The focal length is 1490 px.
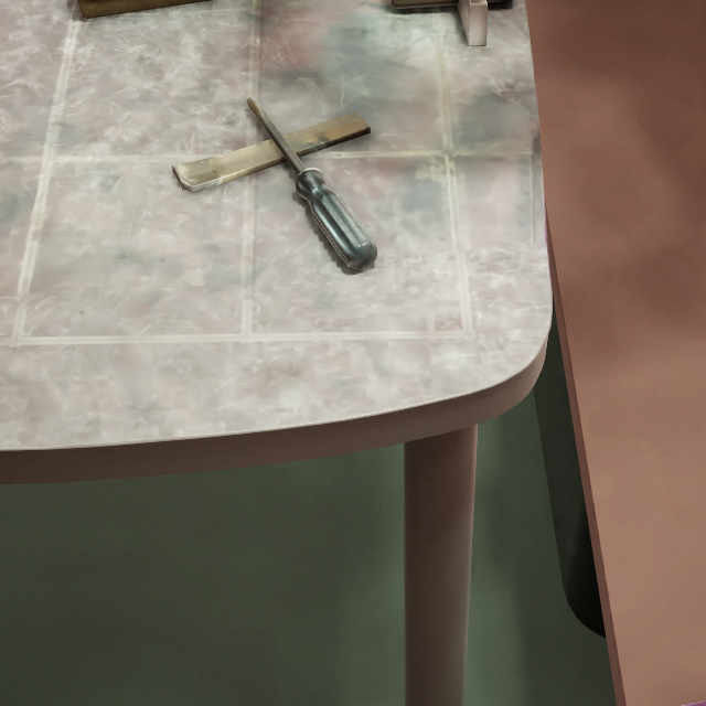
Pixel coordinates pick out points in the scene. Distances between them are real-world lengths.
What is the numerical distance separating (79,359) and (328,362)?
16.5 centimetres

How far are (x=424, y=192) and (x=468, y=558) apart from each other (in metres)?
0.311

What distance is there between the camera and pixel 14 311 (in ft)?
3.363

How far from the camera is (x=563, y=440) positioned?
1638 mm

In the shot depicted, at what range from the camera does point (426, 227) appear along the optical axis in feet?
3.548

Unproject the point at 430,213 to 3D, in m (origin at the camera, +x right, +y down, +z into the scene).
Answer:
(0.057, -0.102, 1.092)

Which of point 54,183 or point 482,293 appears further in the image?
point 54,183

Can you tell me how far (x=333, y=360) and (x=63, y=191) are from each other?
26.3 centimetres

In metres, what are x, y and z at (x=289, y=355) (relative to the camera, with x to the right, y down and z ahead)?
(-0.042, 0.002, 0.998)

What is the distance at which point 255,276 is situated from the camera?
104.8cm

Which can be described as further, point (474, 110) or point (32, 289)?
point (474, 110)

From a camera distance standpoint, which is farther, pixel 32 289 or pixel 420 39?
pixel 420 39

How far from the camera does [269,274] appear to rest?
1.050 m

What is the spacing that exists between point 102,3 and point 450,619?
59.1 cm

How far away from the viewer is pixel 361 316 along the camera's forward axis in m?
1.022

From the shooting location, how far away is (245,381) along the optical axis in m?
0.983

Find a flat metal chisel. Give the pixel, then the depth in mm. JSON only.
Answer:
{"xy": [256, 153], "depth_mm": 1125}

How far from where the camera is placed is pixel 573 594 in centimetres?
162.4
